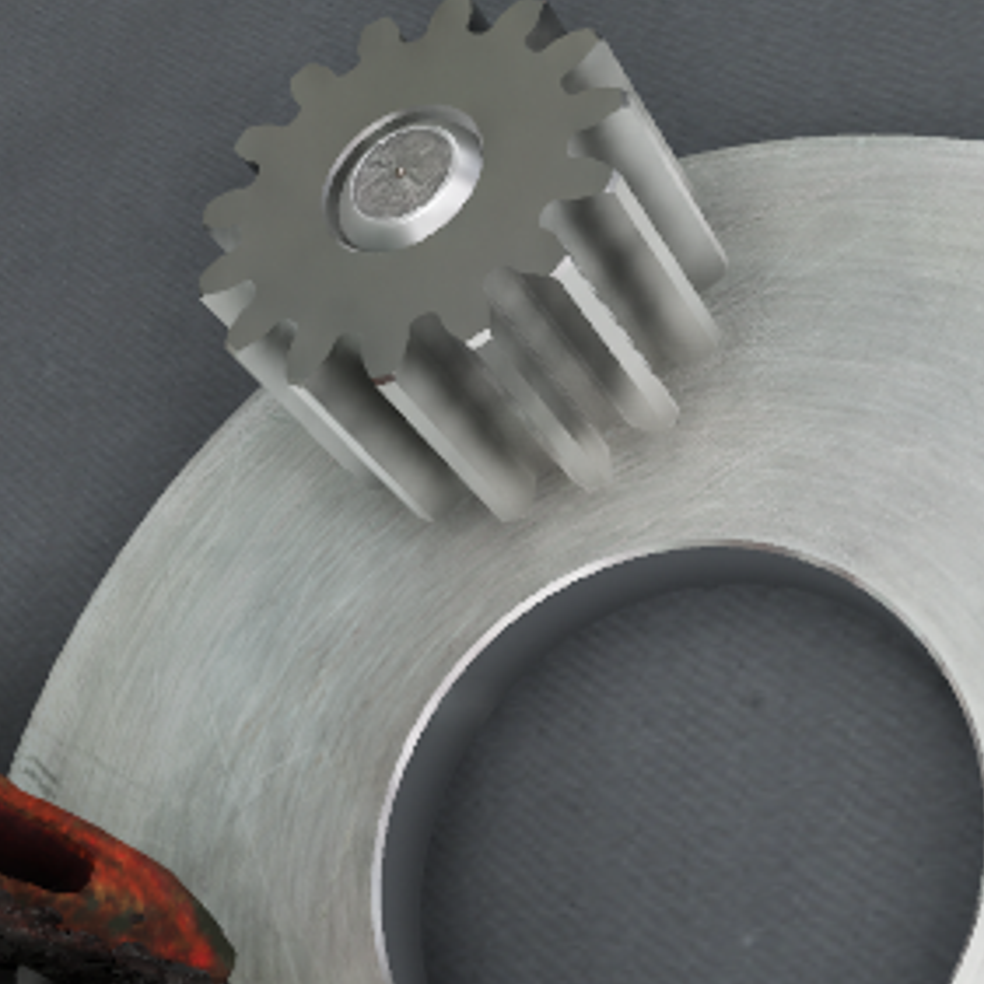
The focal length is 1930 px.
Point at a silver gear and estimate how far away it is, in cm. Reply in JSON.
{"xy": [488, 323], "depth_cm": 15.4}
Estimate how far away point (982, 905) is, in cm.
13.8
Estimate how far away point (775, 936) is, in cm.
15.2
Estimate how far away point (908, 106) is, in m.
0.191
